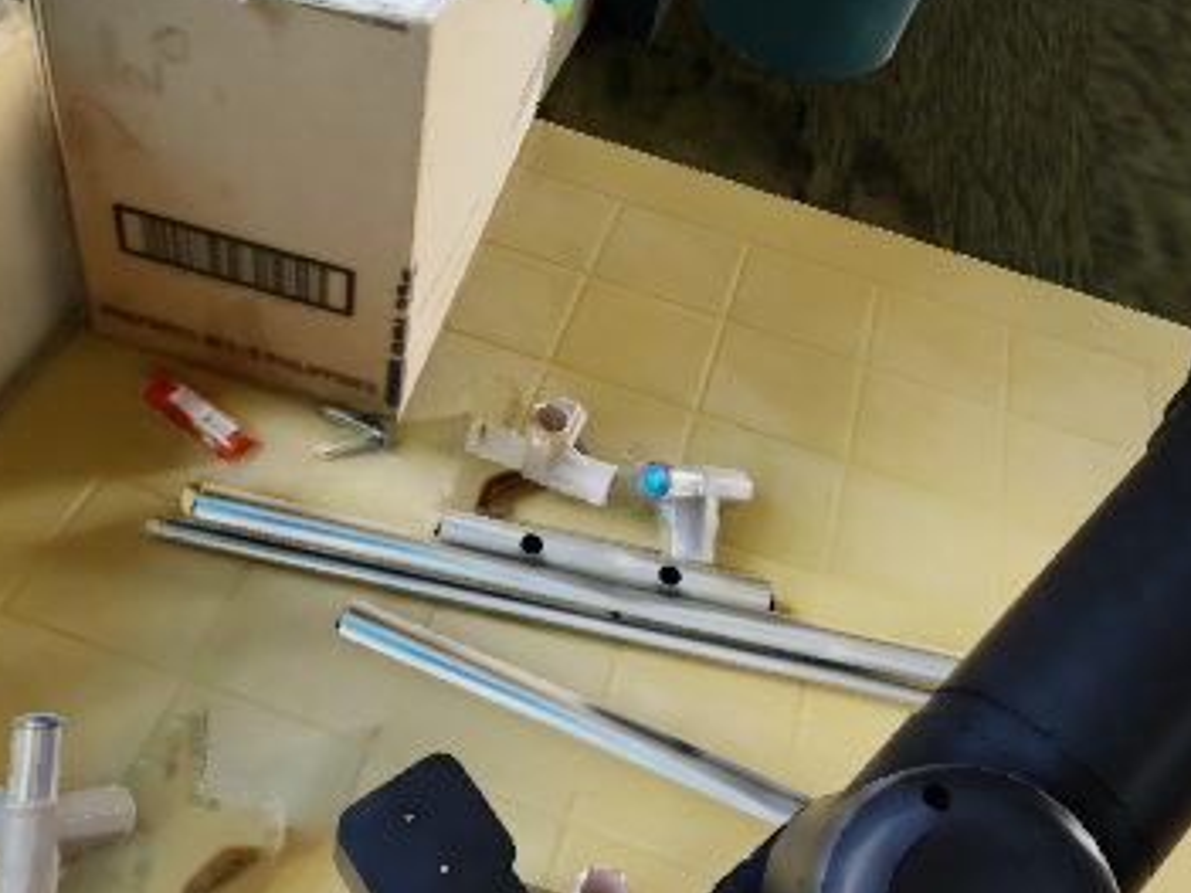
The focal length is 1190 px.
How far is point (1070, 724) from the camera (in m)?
0.325
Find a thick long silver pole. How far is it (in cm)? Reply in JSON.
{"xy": [592, 585], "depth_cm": 69.3}
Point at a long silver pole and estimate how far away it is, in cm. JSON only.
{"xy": [547, 711], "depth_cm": 63.8}
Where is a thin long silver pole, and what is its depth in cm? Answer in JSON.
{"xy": [273, 544], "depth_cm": 69.0}
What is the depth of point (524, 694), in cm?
64.0
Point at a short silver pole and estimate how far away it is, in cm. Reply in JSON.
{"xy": [744, 592], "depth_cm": 70.5}
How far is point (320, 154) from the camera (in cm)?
63.0
